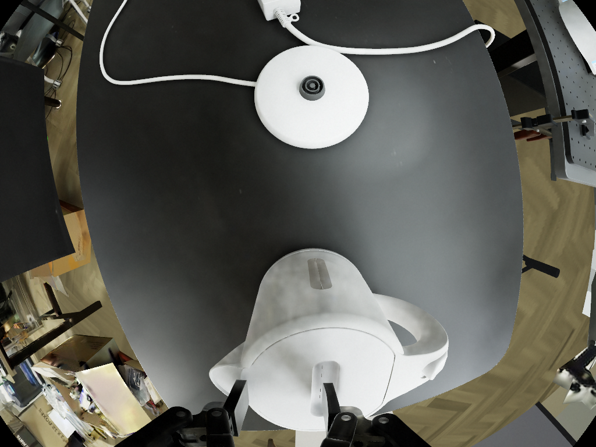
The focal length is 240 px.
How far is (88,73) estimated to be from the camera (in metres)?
0.255

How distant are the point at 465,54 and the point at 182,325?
59.1 centimetres

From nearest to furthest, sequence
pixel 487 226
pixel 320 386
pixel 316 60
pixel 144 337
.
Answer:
pixel 320 386
pixel 316 60
pixel 487 226
pixel 144 337

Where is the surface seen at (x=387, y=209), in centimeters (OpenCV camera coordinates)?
(10.8, -1.7, 28.3)

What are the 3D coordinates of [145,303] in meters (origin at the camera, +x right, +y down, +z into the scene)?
(-0.233, 0.122, 0.308)

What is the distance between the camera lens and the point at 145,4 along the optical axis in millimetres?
237

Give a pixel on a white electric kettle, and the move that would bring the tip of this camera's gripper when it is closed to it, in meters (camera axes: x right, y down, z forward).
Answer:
[328, 332], offset (0.027, -0.050, -0.005)

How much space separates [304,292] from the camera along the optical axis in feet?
0.558

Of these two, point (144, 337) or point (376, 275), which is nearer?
point (376, 275)

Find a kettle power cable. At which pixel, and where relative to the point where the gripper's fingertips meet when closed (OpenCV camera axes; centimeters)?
(249, 82), offset (-5.0, -28.3, 11.7)

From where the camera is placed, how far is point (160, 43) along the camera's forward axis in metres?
0.252

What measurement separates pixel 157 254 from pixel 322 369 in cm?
26.4

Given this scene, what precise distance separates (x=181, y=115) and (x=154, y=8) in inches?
9.22

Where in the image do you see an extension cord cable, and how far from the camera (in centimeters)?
[356,52], 24.7 centimeters

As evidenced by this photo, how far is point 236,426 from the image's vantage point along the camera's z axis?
99 millimetres

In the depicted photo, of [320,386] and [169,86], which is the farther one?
[169,86]

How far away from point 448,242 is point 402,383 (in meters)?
0.213

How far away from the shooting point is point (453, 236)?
0.286m

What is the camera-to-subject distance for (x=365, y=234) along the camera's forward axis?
0.942 ft

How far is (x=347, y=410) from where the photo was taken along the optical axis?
106 millimetres
